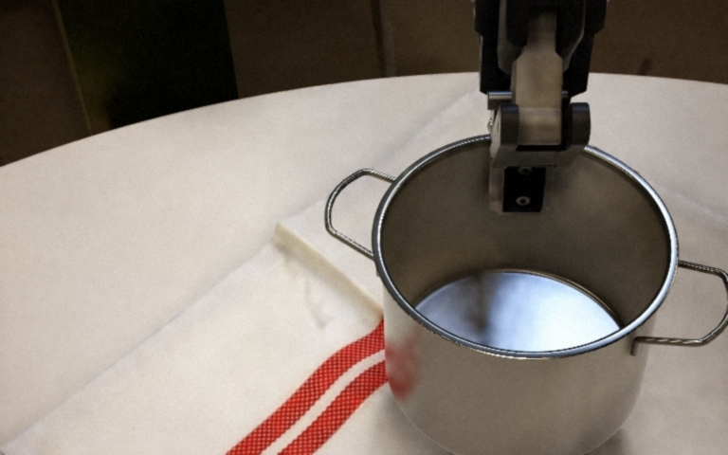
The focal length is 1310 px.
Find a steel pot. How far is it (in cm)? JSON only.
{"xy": [542, 343], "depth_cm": 46.9}
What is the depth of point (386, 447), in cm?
47.2
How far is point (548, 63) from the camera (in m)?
0.36
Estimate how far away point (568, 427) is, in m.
0.42
